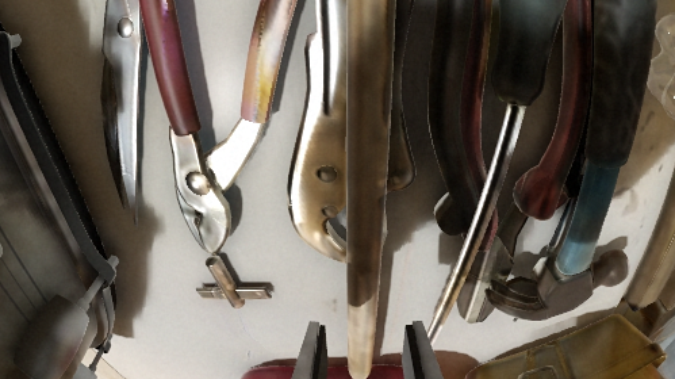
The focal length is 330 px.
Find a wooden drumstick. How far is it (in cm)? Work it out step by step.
Location: (368, 96)
Endpoints: (346, 99), (390, 100)
Size in the image = sqrt((390 - 346)^2 + (100 - 99)^2) = 44 px
Physical size: about 1.4 cm
Depth = focal length * physical size / size in the image = 330 * 1.4 / 44 = 10.5 cm
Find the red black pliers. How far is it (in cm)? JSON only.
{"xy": [459, 6], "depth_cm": 9.5}
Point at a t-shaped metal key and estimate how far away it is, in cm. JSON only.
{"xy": [229, 287], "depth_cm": 15.9}
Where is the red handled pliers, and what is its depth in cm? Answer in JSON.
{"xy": [213, 171], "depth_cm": 12.9}
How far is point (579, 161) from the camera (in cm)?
12.3
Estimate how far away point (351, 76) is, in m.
0.10
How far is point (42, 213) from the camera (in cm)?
11.2
